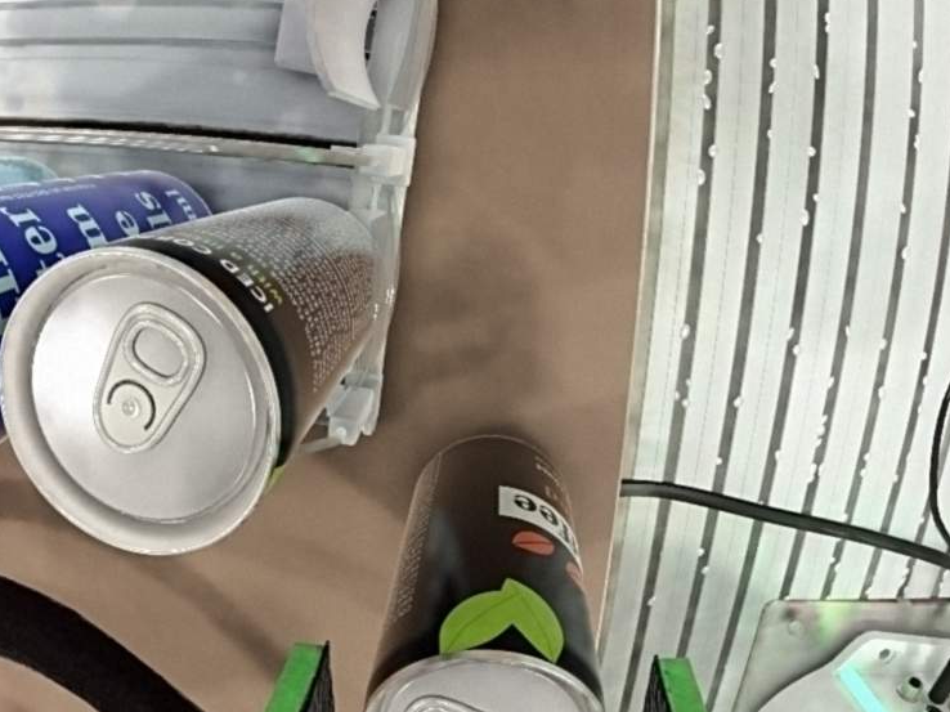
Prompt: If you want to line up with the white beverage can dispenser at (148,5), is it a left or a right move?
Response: Left, I think.

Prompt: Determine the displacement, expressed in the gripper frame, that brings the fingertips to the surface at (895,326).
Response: You'd move 22.3 cm to the right, 4.5 cm up and 23.1 cm forward.

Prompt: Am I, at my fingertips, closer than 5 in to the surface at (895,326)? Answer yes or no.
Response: No

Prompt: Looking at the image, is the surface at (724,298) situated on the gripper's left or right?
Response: Right, judging by the image.

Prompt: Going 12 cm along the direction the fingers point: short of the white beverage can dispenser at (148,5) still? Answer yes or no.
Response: No

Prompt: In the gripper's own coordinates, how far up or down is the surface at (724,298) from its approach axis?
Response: The up/down move of the end effector in its own frame that lines it up with the surface at (724,298) is 5.6 cm up.

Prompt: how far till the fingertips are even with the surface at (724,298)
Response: 23.0 cm more.

